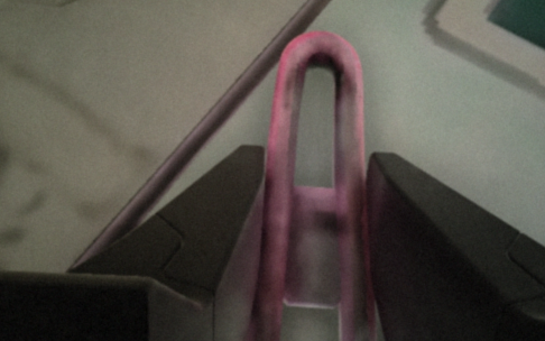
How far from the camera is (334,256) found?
0.106 metres

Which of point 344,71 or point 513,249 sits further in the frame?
point 344,71

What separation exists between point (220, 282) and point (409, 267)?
3.2 cm

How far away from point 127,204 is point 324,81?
0.048 meters

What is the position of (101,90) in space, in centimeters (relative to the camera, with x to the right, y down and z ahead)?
(-3.5, -1.6, 13.4)

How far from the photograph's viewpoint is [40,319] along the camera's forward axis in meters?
0.037

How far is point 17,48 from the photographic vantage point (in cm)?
13.8

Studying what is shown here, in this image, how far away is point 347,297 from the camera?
101 millimetres

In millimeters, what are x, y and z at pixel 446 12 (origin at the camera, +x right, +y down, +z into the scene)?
(39, -36, 148)

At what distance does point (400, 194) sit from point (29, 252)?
6.7cm

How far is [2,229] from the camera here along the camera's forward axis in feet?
0.388

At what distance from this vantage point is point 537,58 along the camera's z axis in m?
0.143

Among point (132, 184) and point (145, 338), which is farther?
point (132, 184)

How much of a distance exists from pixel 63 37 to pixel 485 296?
107 mm

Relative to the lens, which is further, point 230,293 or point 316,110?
point 316,110

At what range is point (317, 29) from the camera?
0.145 m

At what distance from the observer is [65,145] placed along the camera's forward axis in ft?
0.417

